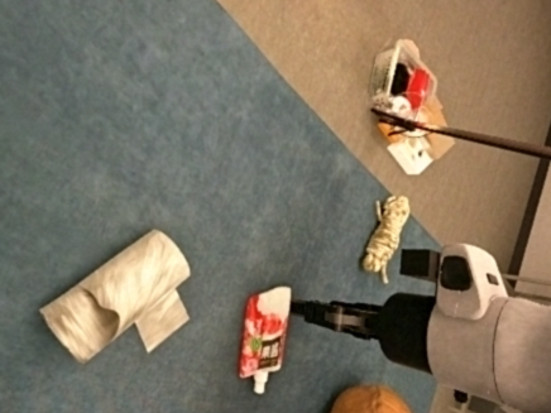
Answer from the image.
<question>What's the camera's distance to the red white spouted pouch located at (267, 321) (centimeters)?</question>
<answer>48.9 cm</answer>
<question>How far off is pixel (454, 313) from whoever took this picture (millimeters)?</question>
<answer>317 mm</answer>
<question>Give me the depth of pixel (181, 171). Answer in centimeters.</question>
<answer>39.9 cm</answer>
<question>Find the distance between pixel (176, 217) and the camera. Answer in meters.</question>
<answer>0.395 m</answer>
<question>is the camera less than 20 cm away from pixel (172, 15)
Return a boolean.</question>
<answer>false</answer>
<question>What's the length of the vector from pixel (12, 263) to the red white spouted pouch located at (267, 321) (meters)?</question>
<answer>0.346 m</answer>
